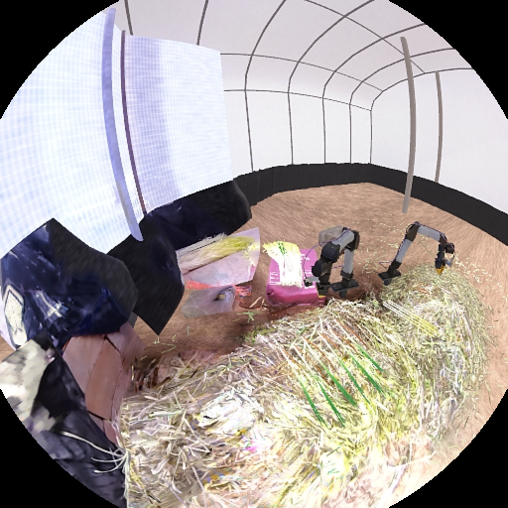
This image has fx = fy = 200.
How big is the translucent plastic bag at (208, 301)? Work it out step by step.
Actual size ≈ 37.9 cm
Edge pixels: (182, 306), (236, 296)
Size in the image = √((236 − 182)² + (306 − 296)²) = 55 px
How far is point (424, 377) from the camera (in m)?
0.621
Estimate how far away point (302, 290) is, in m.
1.216
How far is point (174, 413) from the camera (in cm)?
59.8
